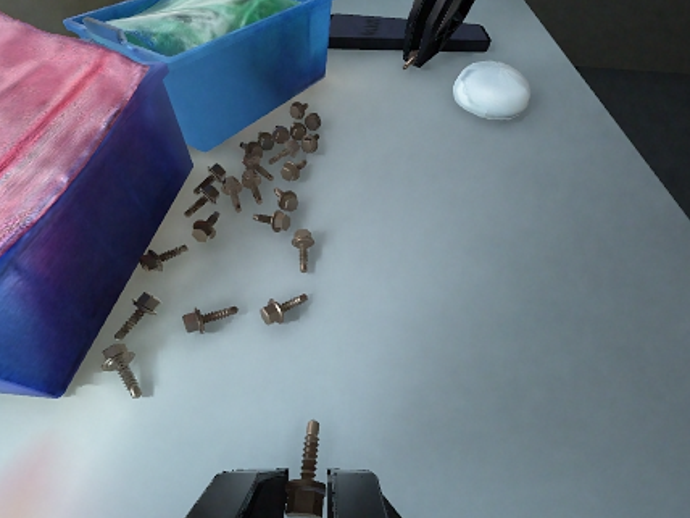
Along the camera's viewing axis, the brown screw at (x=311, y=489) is 6.6 cm out.
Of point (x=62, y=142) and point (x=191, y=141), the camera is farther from point (x=191, y=141).
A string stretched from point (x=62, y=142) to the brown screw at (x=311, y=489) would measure 12.7 cm.
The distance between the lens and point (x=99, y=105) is 11.3 cm.
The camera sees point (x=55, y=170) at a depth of 9.3 cm.
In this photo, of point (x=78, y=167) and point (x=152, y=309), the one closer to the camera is point (x=78, y=167).
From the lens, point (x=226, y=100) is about 19.0 cm away.
